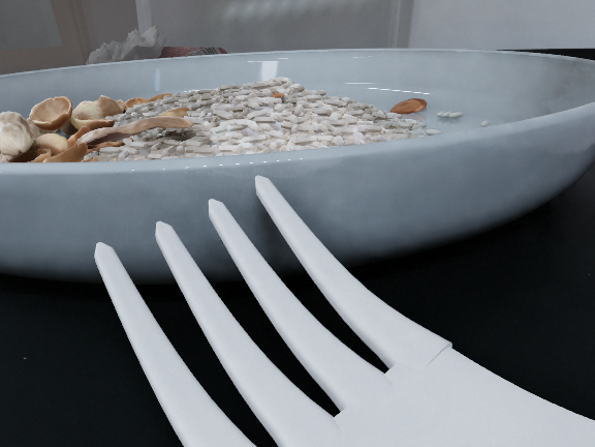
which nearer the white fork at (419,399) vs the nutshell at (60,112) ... the white fork
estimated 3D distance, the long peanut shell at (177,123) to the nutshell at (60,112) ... 6.7 cm
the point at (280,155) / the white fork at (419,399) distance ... 2.9 cm
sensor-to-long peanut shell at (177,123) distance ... 12.4 cm
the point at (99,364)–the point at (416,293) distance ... 4.6 cm
